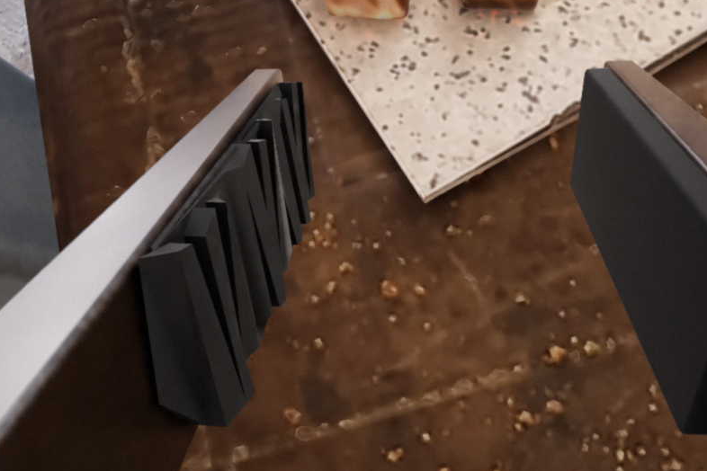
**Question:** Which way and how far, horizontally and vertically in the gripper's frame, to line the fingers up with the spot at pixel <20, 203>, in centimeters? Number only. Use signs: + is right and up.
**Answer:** -22.9, -12.4

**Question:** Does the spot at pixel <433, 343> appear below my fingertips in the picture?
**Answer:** yes

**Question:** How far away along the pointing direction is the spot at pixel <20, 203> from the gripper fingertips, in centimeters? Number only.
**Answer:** 18.5

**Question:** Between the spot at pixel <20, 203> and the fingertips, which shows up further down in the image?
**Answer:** the spot at pixel <20, 203>

